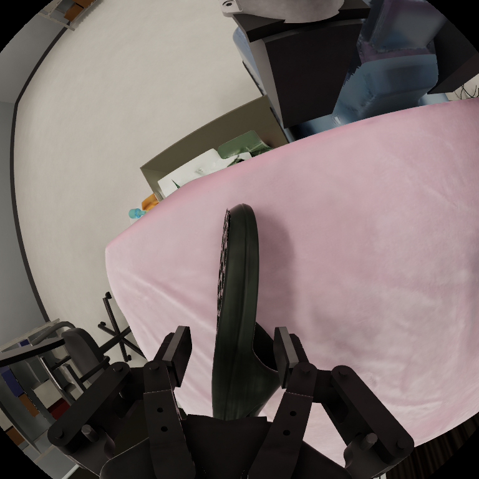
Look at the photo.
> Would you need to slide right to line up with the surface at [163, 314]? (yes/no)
No
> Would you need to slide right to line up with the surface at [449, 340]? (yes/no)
Yes
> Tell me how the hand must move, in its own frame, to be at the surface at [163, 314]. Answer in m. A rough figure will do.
Left by 0.10 meters; down by 0.06 meters; forward by 0.13 meters
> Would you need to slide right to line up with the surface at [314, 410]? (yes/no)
Yes
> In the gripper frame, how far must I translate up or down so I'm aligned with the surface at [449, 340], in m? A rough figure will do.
Down by 0.08 meters
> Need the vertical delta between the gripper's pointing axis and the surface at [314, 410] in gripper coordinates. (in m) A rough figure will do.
Down by 0.21 meters
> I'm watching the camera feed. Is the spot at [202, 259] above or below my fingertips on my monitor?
Above
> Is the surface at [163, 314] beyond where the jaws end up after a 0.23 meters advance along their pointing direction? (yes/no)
No
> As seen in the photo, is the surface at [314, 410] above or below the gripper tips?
Below
